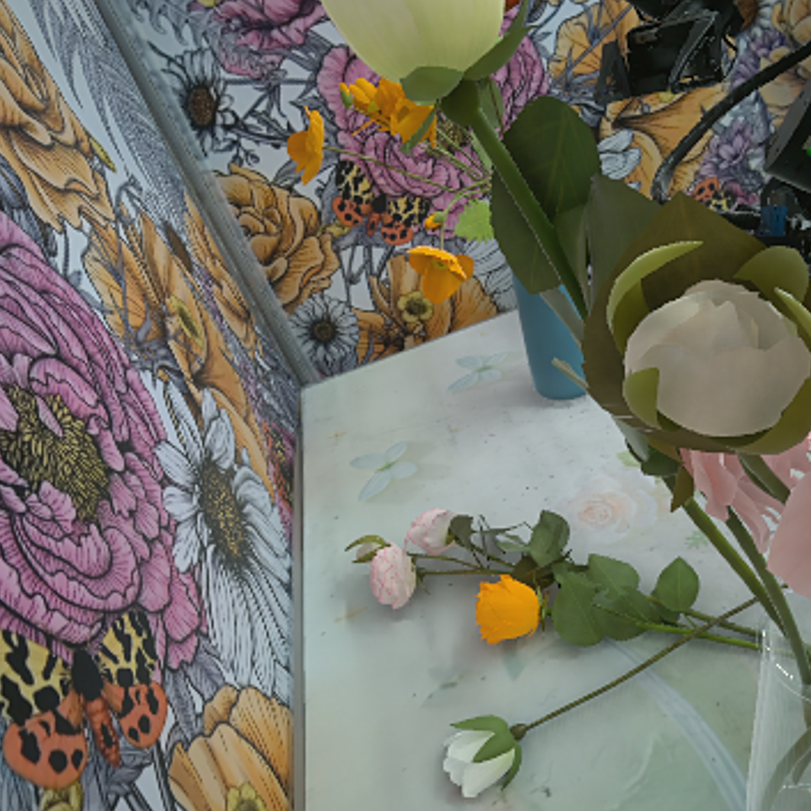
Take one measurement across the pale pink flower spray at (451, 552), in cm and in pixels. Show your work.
Real size ≈ 19.4 cm
Opposite edges: (370, 563), (569, 538)
Apparent size = √((569 − 370)² + (563 − 538)²) = 201 px
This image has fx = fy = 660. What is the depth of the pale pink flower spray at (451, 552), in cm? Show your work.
Distance = focal length × real size ÷ apparent size = 660 × 19.4 ÷ 201 = 63.7 cm
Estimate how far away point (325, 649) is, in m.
0.64
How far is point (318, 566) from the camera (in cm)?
74.0
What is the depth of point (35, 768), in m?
0.31
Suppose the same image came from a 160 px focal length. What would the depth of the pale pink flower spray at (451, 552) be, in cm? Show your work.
Distance = focal length × real size ÷ apparent size = 160 × 19.4 ÷ 201 = 15.4 cm
